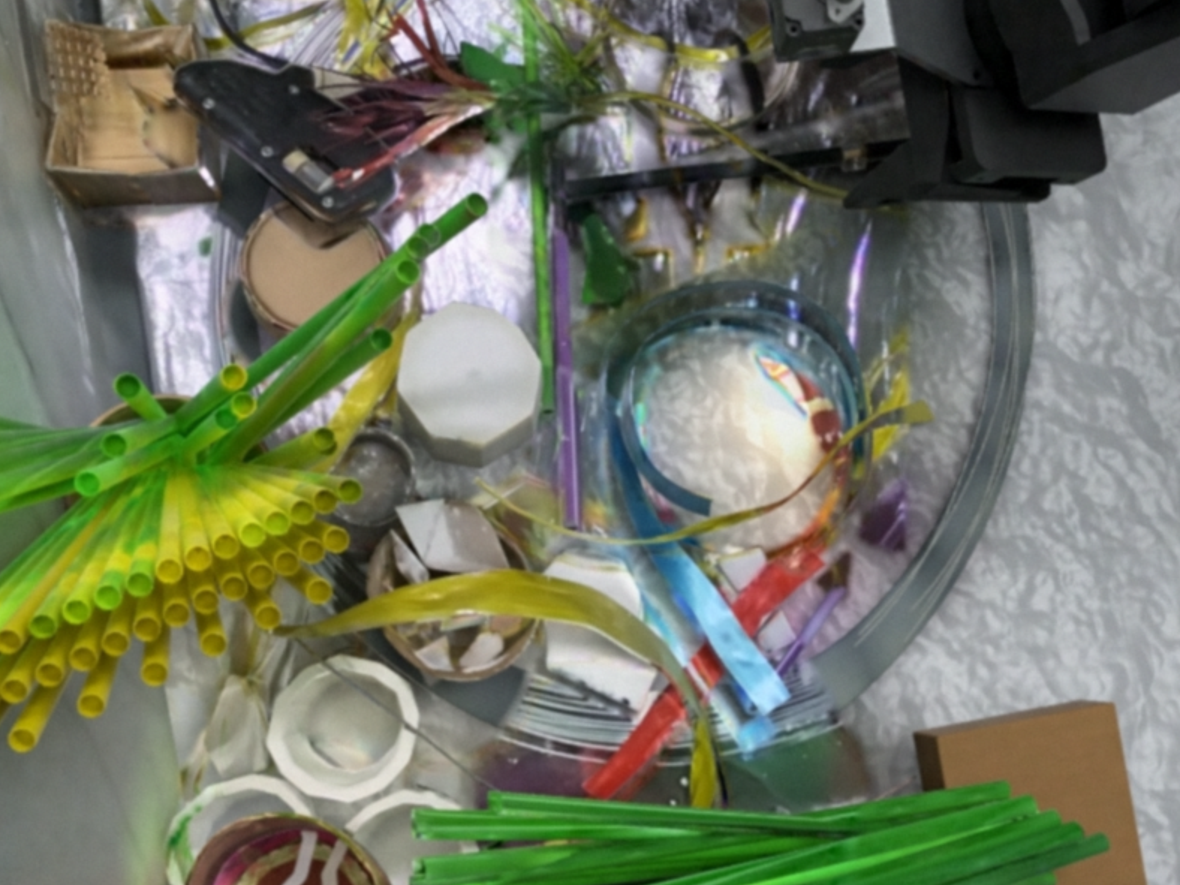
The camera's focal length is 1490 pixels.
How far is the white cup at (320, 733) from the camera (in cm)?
55.6
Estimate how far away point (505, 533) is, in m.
0.614
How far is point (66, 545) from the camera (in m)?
0.409
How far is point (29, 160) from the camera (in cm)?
53.3
